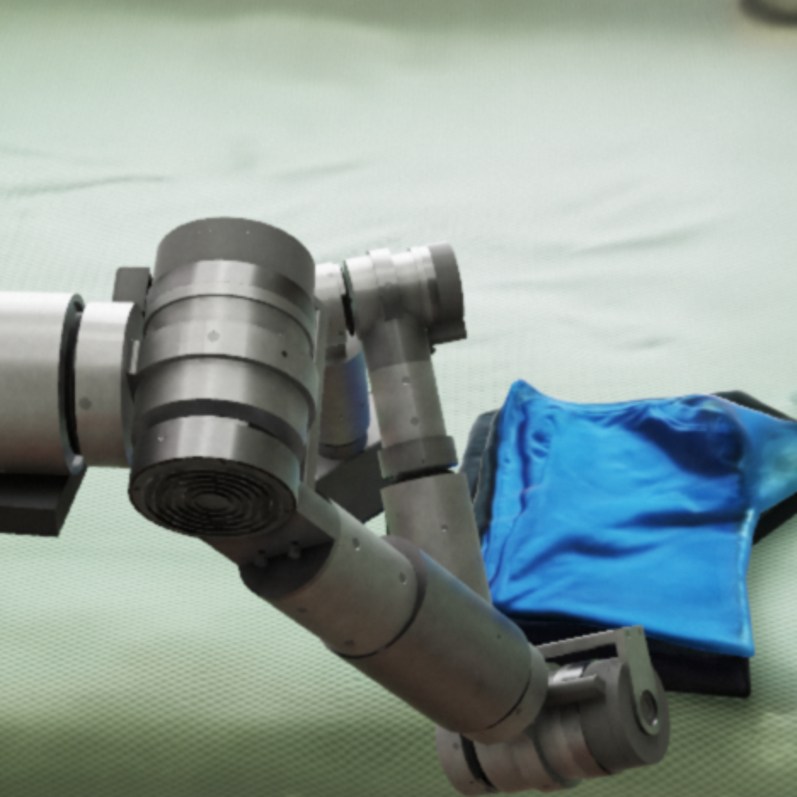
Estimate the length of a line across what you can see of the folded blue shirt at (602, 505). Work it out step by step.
True size ≈ 23.4 cm
Edges: (477, 485), (754, 530)
Size in the image = √((754 − 477)² + (530 − 485)²) = 281 px
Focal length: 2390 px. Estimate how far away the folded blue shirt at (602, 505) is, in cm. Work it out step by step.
Distance = focal length × true size ÷ size in the image = 2390 × 23.4 ÷ 281 = 199.0 cm
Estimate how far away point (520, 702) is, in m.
1.521
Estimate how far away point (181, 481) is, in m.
1.300
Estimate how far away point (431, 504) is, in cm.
161.1
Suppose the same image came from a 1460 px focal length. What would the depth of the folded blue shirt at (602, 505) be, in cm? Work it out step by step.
Distance = focal length × true size ÷ size in the image = 1460 × 23.4 ÷ 281 = 121.6 cm
